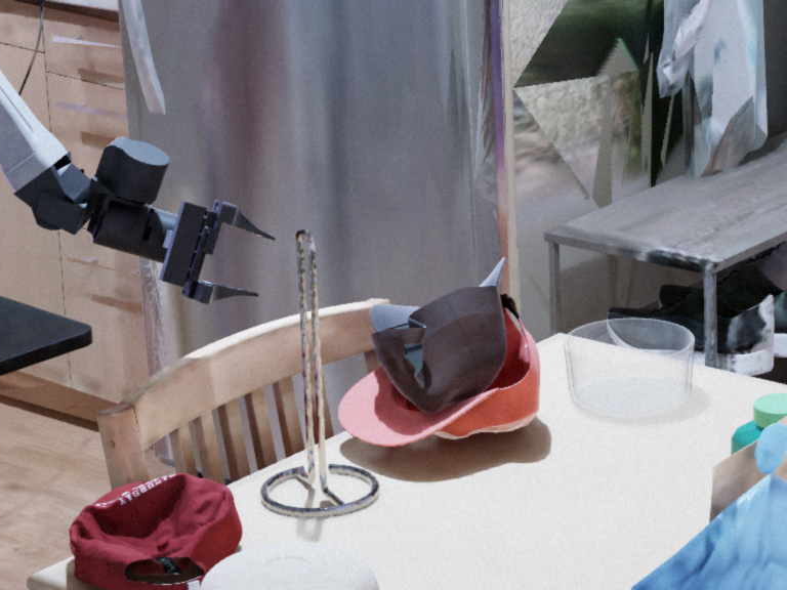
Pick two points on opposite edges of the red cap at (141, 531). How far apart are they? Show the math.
Actual size: about 18.3 cm
Edge pixels: (68, 531), (242, 531)
Size in the image = 242 - 68 = 174 px
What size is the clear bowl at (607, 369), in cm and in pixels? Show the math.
Actual size: about 14.5 cm
Edge pixels: (566, 368), (692, 368)
Size in the image = 692 - 566 = 126 px
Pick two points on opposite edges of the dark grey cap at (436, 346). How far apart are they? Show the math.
Actual size: about 15.2 cm
Edge pixels: (383, 366), (504, 321)
Size in the image = sqrt((504 - 383)^2 + (366 - 321)^2) = 129 px
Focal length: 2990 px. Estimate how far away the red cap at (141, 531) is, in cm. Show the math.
Distance from the camera = focal length * actual size / size in the image = 2990 * 18.3 / 174 = 314.5 cm
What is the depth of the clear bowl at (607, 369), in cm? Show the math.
Distance from the camera = focal length * actual size / size in the image = 2990 * 14.5 / 126 = 344.1 cm
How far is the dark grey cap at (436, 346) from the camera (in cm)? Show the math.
Distance from the camera = focal length * actual size / size in the image = 2990 * 15.2 / 129 = 352.3 cm
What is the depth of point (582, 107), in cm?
476.6
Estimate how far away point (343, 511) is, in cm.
324.6
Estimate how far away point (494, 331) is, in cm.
338.4
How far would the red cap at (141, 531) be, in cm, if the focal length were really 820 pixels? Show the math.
Distance from the camera = focal length * actual size / size in the image = 820 * 18.3 / 174 = 86.2 cm
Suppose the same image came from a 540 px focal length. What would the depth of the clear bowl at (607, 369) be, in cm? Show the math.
Distance from the camera = focal length * actual size / size in the image = 540 * 14.5 / 126 = 62.1 cm
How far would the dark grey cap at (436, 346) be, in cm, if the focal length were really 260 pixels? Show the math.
Distance from the camera = focal length * actual size / size in the image = 260 * 15.2 / 129 = 30.6 cm
